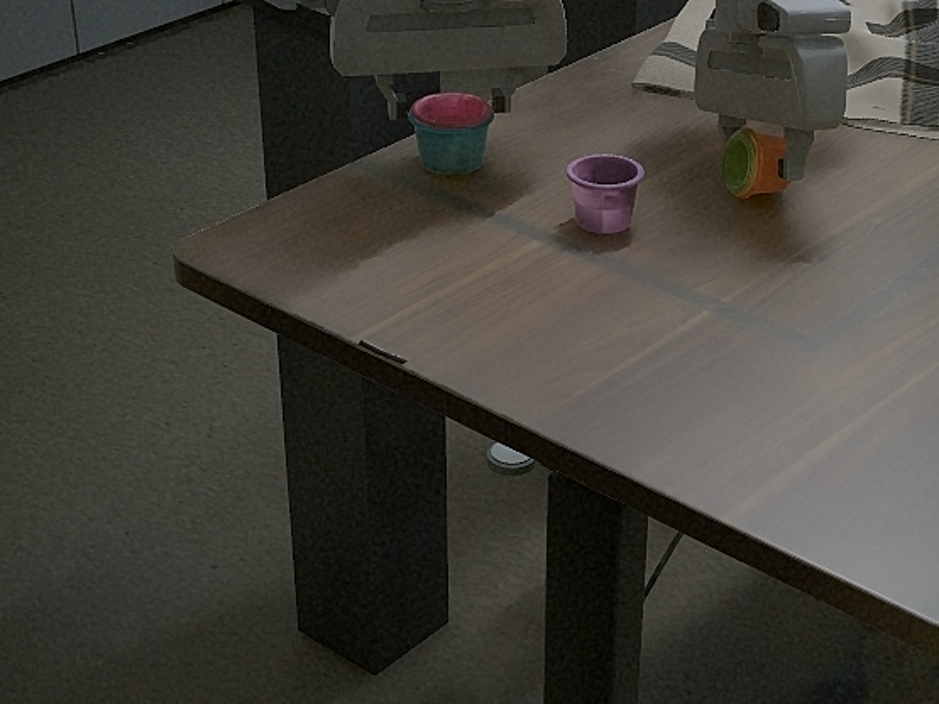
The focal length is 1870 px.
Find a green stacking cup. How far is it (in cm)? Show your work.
Pixel: (736, 166)
Endpoints: (737, 134), (737, 192)
Size in pixels = 192 − 134 = 58 px
Actual size ≈ 5.0 cm
Distance from the camera = focal length × actual size / size in pixels = 1870 × 5.0 / 58 = 161.2 cm
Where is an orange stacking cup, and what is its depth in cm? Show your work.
Pixel: (770, 181)
Endpoints: (764, 134), (764, 192)
Size in pixels = 192 − 134 = 58 px
Actual size ≈ 5.0 cm
Distance from the camera = focal length × actual size / size in pixels = 1870 × 5.0 / 58 = 161.2 cm
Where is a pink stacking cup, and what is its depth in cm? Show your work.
Pixel: (433, 107)
Endpoints: (411, 110), (492, 110)
Size in pixels = 492 − 411 = 81 px
Actual size ≈ 7.0 cm
Distance from the camera = focal length × actual size / size in pixels = 1870 × 7.0 / 81 = 161.6 cm
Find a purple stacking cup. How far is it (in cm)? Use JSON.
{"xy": [613, 198], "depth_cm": 153.1}
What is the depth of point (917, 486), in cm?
126.1
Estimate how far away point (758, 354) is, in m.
1.40
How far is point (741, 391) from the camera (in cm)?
135.4
